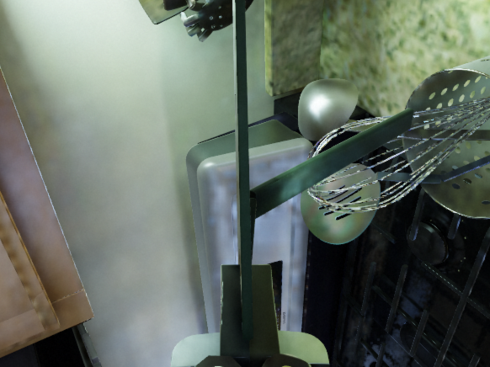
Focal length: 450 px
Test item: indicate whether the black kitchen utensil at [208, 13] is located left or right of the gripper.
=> Left for the black kitchen utensil at [208, 13].
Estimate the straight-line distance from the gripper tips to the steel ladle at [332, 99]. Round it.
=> It's 12 in.
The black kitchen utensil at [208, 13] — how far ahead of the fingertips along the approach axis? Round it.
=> Around 17 in to go.
